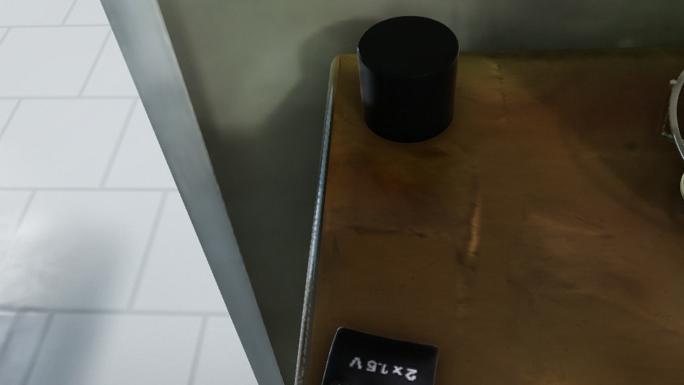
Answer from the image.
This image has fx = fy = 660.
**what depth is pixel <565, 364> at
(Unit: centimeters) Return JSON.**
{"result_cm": 28.0}

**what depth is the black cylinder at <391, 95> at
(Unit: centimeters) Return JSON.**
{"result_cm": 35.1}

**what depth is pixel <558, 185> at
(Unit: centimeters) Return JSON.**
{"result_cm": 34.6}

